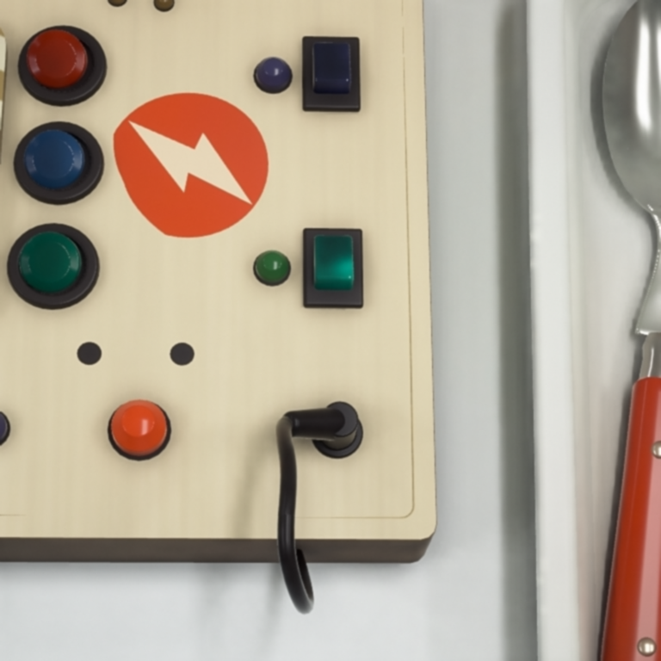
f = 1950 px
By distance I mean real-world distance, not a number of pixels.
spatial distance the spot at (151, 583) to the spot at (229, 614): 2.1 centimeters.
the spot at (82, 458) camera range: 47.0 centimeters.
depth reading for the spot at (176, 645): 48.5 centimeters.
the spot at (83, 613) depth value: 48.6 centimeters.
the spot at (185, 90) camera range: 50.2 centimeters.
